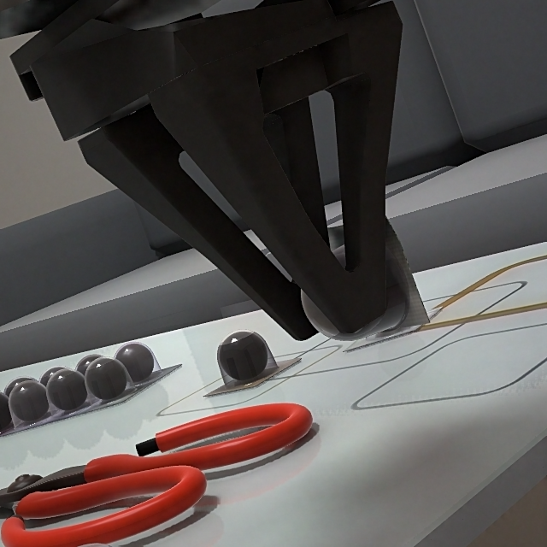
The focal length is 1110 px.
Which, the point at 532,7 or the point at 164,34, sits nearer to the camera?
the point at 164,34

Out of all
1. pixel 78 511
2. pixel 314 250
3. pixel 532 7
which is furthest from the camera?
pixel 532 7

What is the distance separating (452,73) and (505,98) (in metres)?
0.108

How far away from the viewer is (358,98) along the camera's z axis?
27.8 centimetres

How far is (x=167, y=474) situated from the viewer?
13.59 inches

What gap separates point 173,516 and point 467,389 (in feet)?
0.337

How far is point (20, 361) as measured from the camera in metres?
1.962

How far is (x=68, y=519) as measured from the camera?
1.252ft

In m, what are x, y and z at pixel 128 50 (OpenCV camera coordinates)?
(-0.034, -0.052, 0.260)

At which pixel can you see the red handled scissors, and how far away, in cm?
[295,422], 36.5 cm

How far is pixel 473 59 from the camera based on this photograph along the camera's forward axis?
5.998 ft

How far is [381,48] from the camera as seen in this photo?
274mm

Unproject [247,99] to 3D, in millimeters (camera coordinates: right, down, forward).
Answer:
(-6, -39, 249)

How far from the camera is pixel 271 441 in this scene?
35.8 cm

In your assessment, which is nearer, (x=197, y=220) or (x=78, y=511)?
(x=197, y=220)

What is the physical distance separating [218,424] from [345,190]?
0.506ft

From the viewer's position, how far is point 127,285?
2.030 m

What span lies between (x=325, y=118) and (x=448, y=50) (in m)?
0.311
